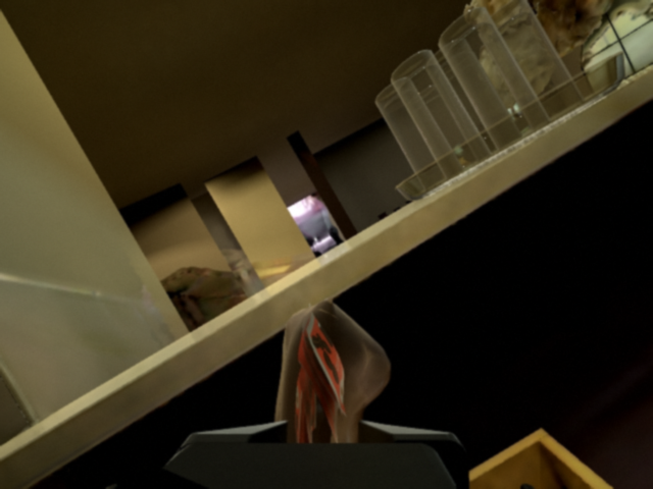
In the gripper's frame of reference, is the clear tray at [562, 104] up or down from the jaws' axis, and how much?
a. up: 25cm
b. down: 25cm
a.

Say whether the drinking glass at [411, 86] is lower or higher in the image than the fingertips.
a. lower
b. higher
b.

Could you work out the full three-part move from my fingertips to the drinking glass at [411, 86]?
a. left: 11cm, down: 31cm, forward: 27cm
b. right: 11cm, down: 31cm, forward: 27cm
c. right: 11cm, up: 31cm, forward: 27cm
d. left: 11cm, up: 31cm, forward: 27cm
c.

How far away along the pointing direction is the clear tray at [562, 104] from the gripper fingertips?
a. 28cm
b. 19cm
b.

